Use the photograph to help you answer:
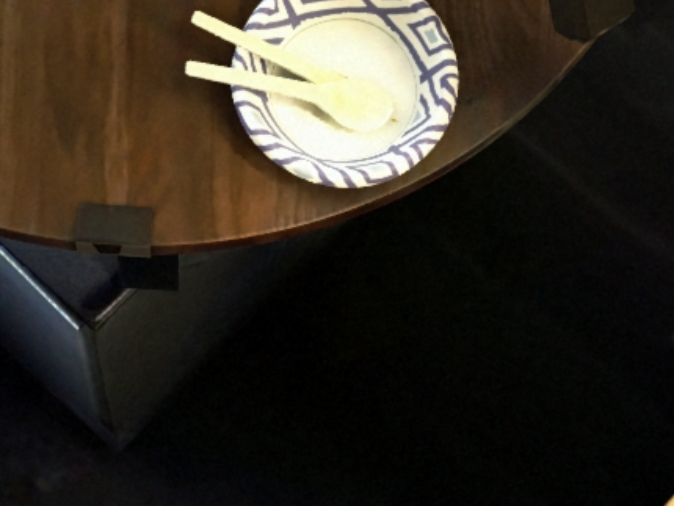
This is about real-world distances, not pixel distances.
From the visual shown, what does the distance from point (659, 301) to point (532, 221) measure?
15.8 cm

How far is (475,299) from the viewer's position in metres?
2.964

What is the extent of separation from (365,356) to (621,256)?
293mm

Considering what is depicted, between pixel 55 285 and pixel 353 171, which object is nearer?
pixel 353 171

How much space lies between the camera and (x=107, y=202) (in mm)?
1887

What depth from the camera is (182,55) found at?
6.291 ft

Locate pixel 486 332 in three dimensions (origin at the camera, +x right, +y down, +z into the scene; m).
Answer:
(0.157, 0.084, 2.955)

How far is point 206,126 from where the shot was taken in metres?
1.904

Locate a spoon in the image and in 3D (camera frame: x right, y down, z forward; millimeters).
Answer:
(342, 99), at (4, -104, 1902)

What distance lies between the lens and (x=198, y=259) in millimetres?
2489

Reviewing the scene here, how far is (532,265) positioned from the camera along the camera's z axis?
297.7 centimetres

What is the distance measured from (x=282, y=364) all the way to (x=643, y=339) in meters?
0.380

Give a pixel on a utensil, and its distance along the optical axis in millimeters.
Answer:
(275, 57), 1877 millimeters

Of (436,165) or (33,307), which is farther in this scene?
(33,307)

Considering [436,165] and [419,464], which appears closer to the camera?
[436,165]

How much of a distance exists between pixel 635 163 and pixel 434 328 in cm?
28.4

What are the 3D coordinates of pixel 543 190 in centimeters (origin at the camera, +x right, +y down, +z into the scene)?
(21.9, -6.7, 300.0)

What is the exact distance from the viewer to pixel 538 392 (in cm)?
294.0

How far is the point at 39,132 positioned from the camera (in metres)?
1.899
